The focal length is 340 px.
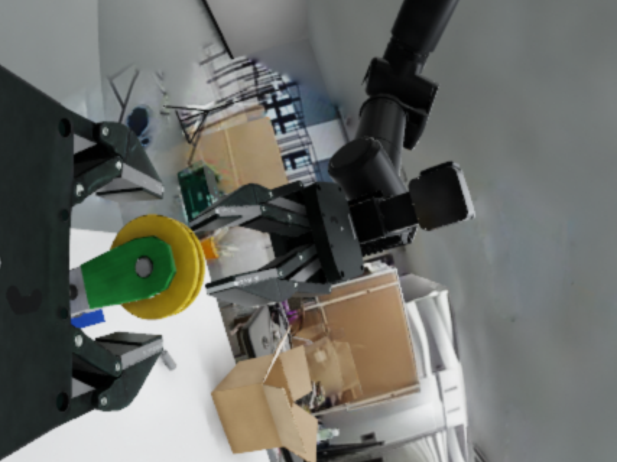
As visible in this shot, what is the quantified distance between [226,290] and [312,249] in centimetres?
8.5

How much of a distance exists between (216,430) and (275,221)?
18.45 inches

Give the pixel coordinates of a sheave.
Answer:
[194,267]

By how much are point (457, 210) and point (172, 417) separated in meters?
0.435

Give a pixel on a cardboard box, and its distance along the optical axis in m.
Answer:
[260,415], 0.537 m

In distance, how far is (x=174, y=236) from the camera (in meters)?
0.165

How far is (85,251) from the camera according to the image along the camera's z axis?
0.335 metres

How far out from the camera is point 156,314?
0.160m

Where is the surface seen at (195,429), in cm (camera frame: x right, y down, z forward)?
(-17.5, 30.4, 44.3)

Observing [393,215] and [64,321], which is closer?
[64,321]

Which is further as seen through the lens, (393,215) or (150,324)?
(150,324)

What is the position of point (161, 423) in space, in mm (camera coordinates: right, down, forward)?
(-192, 246, 362)

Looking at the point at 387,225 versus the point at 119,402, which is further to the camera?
the point at 387,225

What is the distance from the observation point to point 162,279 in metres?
0.157

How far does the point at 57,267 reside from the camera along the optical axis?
66mm

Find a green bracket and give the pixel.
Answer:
(98, 273)

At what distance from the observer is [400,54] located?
52.4 cm

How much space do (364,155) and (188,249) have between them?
0.269 m

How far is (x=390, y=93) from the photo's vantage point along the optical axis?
21.51 inches

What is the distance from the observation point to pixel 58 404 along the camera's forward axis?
0.198 feet
